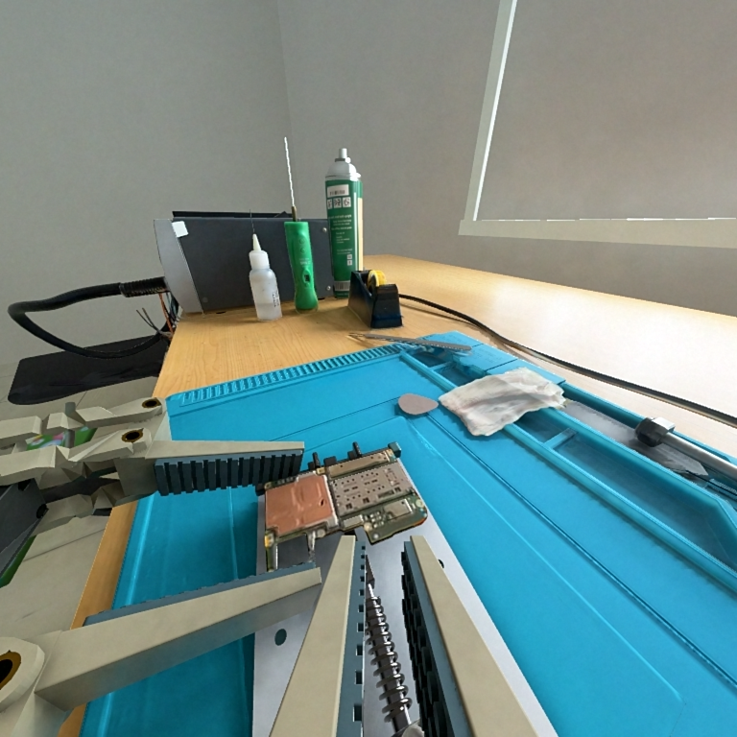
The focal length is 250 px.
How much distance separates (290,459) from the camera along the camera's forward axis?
11.3cm

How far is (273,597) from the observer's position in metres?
0.070

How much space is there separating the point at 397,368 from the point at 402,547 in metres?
0.165

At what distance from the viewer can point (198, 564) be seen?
109 mm

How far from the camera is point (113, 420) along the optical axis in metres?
0.098

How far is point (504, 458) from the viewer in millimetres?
159

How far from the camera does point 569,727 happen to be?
0.074 metres

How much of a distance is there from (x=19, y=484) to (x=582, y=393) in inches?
12.13

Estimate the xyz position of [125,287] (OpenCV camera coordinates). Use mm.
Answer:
(-339, -113, 351)

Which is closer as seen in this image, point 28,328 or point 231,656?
point 231,656

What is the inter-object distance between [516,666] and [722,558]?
0.114 meters

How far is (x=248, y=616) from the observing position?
0.225ft

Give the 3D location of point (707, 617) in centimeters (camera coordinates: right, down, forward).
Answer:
(12.8, 9.4, 9.5)

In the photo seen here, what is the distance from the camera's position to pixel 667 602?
0.099 metres

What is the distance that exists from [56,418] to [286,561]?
10.2cm

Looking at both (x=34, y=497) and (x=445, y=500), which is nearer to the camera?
(x=34, y=497)

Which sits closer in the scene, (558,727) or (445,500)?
(558,727)
